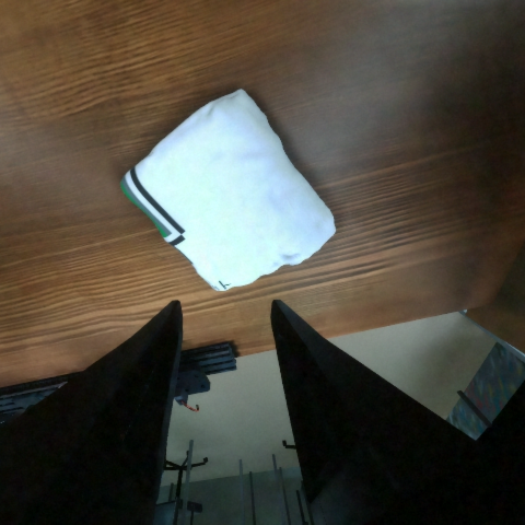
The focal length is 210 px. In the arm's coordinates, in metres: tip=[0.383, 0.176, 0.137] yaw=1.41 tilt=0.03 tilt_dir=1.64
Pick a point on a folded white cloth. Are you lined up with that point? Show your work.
Folded white cloth: at (197, 195)
Spot straight below the gripper: (225, 220)
Gap right in the picture ≈ -0.028 m
Gap up in the picture ≈ 0.022 m
Picture right, in the arm's axes = (cos(yaw), sin(yaw)) = (cos(1.41), sin(1.41)) = (0.160, 0.987)
Picture up, in the arm's axes = (-sin(yaw), cos(yaw)) = (-0.987, 0.160)
Move = gap right · picture right + gap up · picture up = -0.028 · (0.160, 0.987) + 0.022 · (-0.987, 0.160) = (-0.026, -0.024) m
Goal = tip + move = (0.383, 0.176) + (-0.026, -0.024) = (0.357, 0.152) m
Distance to move = √((-0.026)² + (-0.024)²) = 0.035 m
Lined up (within 0.02 m)? 0.035 ≥ 0.02, so no
